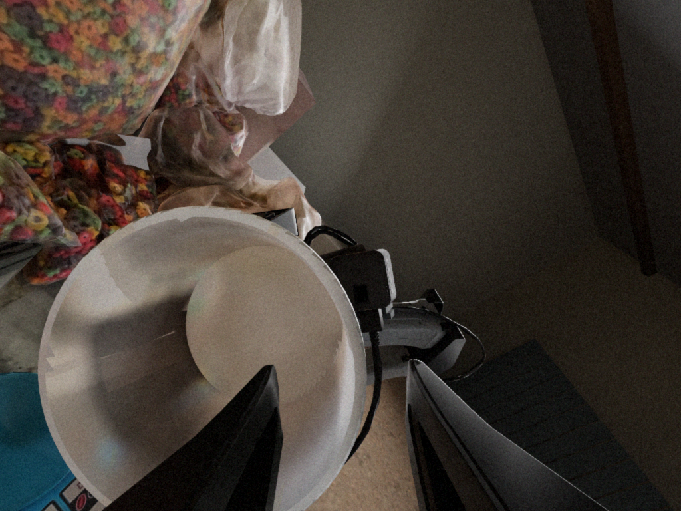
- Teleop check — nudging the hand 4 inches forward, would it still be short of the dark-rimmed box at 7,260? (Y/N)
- Y
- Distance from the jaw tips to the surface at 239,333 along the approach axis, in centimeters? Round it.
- I'd say 6 centimeters.
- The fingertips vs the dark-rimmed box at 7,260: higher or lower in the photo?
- The fingertips are lower in the photo.
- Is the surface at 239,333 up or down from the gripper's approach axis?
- Move down.
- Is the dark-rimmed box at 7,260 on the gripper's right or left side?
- For the dark-rimmed box at 7,260, it's left.
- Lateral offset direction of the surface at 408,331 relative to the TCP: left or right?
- Right.
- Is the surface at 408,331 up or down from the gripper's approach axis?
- It's down in the gripper's frame.
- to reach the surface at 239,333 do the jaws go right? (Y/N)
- N
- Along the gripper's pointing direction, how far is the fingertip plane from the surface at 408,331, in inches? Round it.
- Looks like 10 inches.
